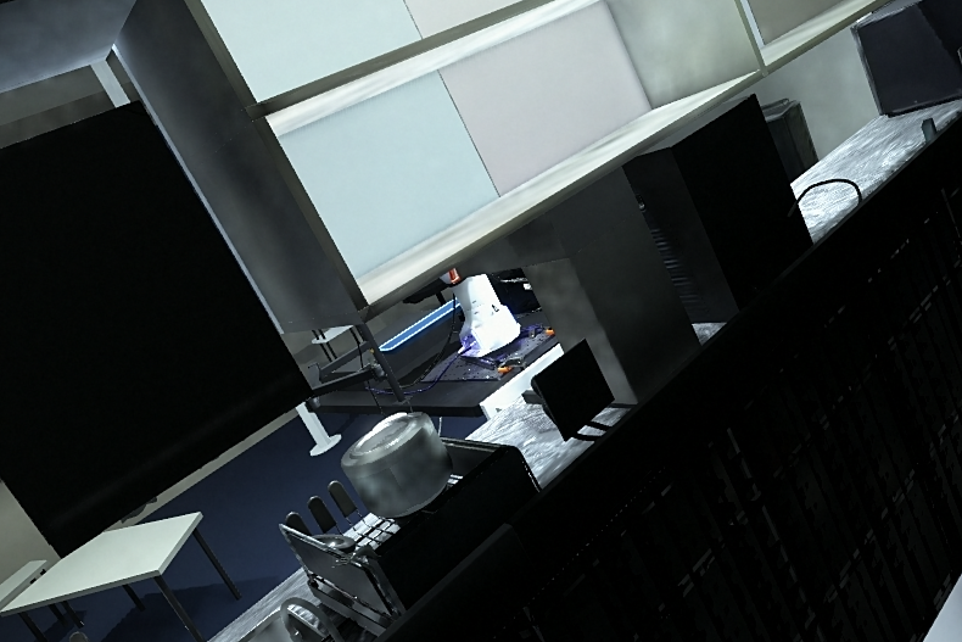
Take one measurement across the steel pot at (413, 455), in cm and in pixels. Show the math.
Physical span ~ 15.6 cm
Edge pixels: (359, 495), (443, 444)
Span in pixels = sqrt((443 - 359)**2 + (495 - 444)**2) = 98 px
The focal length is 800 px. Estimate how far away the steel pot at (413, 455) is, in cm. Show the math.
Depth = focal length * physical span / span in pixels = 800 * 15.6 / 98 = 127.3 cm
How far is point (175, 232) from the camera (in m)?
0.901
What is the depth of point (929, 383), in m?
1.876
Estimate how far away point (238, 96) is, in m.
0.956
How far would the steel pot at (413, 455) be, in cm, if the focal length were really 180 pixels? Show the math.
Depth = focal length * physical span / span in pixels = 180 * 15.6 / 98 = 28.7 cm
